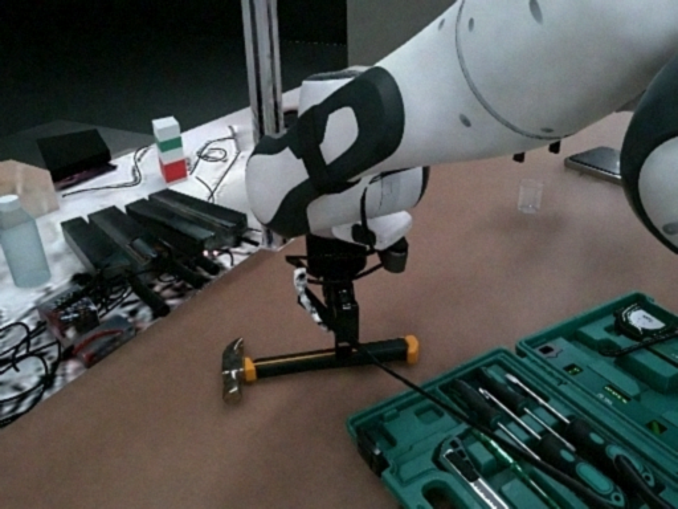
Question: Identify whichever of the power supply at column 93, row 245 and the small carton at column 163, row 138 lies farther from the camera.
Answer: small carton

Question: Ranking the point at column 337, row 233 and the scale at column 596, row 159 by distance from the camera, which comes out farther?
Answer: scale at column 596, row 159

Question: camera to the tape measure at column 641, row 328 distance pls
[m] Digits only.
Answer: 0.818

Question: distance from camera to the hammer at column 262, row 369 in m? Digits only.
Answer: 0.804

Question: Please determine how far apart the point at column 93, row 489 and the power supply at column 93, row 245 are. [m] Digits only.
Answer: 0.538

